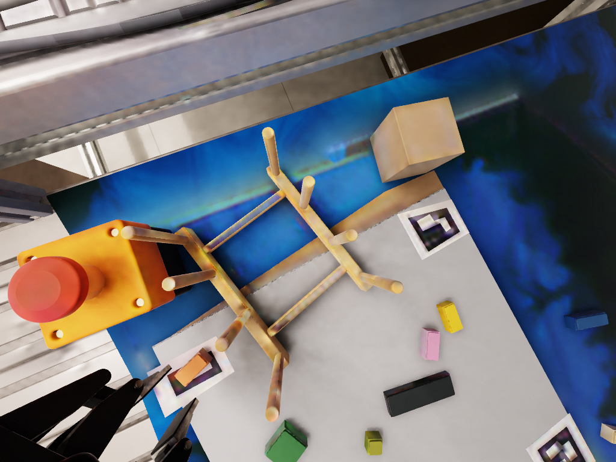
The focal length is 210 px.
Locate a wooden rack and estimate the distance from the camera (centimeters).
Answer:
[269,347], 20.5 centimeters

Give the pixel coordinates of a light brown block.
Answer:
(421,149)

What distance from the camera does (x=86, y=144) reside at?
2.161 ft

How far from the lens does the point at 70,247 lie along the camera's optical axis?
155 millimetres

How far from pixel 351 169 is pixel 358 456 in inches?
12.84

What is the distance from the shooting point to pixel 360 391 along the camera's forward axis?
0.232 m

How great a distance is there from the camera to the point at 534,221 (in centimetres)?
27.7

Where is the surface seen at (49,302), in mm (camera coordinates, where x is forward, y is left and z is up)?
(125, 157, -43)

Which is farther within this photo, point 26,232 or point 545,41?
point 545,41

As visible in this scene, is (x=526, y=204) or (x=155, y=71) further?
(x=526, y=204)

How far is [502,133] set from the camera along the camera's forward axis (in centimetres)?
28.2

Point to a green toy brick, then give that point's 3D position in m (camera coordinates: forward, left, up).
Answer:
[292,440], at (0.210, 0.016, -0.214)

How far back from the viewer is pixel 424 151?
203 mm

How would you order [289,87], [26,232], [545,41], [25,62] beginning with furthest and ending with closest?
[289,87], [545,41], [26,232], [25,62]

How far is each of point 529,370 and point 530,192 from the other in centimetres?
22.8

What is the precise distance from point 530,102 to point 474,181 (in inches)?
5.91

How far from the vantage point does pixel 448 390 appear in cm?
23.3

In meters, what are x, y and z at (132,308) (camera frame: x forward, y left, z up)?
(0.156, 0.133, -0.059)

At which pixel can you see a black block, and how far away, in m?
(435,389), 0.232 m

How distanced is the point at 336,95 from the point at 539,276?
0.992 metres

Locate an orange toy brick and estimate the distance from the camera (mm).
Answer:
(192, 364), 206 mm

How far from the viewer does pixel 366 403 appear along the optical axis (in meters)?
0.232
